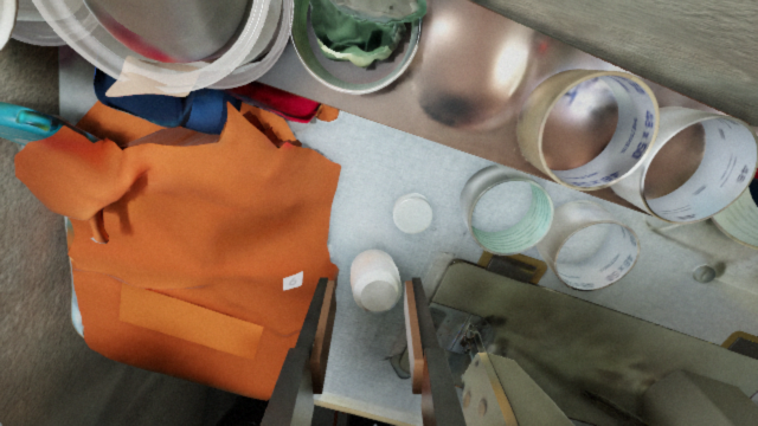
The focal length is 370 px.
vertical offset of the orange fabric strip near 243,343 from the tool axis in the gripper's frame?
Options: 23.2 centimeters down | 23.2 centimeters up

23.2 centimeters down

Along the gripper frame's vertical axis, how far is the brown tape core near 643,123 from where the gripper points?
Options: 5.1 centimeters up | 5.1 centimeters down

5.1 centimeters up

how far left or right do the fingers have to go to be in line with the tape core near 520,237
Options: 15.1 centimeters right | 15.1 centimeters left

15.1 centimeters right

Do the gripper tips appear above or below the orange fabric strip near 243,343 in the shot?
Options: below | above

above

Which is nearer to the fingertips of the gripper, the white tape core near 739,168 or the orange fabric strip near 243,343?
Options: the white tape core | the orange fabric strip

the white tape core

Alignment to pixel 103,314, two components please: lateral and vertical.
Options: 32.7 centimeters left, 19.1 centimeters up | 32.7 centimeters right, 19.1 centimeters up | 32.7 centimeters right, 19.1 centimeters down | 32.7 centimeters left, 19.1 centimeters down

32.7 centimeters left, 19.1 centimeters down

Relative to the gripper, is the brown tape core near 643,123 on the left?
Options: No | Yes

No

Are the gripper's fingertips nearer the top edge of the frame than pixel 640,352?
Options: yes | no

yes

